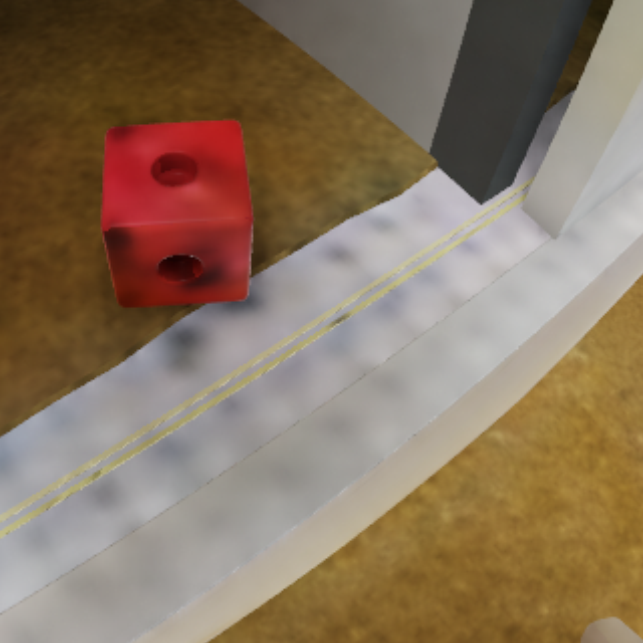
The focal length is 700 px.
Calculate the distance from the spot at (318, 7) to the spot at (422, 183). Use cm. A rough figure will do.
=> Approximately 7 centimeters.
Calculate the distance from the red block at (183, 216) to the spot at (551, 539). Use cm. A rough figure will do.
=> Approximately 34 centimeters.
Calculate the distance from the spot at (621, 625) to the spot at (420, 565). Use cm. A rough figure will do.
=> Approximately 34 centimeters.
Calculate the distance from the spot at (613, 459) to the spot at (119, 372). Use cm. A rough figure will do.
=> Approximately 37 centimeters.
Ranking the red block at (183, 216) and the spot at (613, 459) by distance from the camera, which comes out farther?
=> Probably the spot at (613, 459).
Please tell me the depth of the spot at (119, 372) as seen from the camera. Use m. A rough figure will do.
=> The depth is 0.17 meters.
